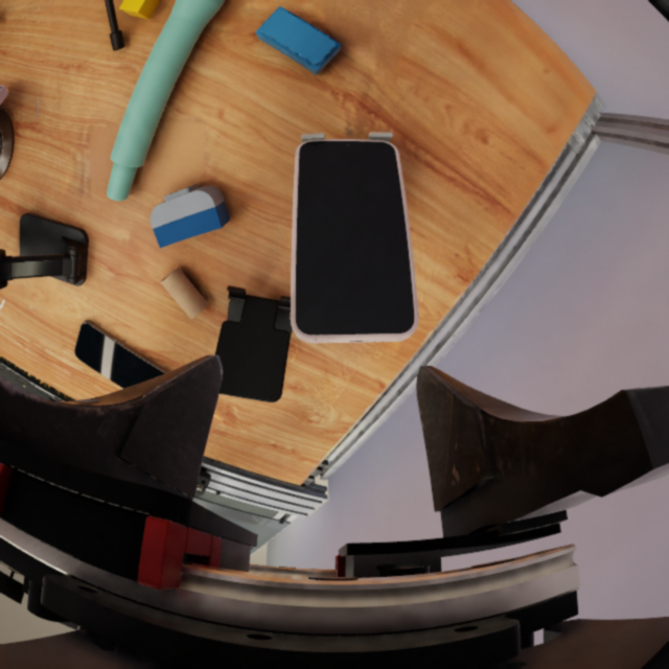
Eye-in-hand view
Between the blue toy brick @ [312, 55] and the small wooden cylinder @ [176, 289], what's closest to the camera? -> the blue toy brick
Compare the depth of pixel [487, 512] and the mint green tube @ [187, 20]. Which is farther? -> the mint green tube @ [187, 20]
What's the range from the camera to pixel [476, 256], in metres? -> 0.321 metres
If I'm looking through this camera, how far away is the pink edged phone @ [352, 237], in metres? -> 0.196 metres
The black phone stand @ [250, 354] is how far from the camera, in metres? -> 0.283 metres
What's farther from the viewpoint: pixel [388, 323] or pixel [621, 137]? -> pixel [621, 137]
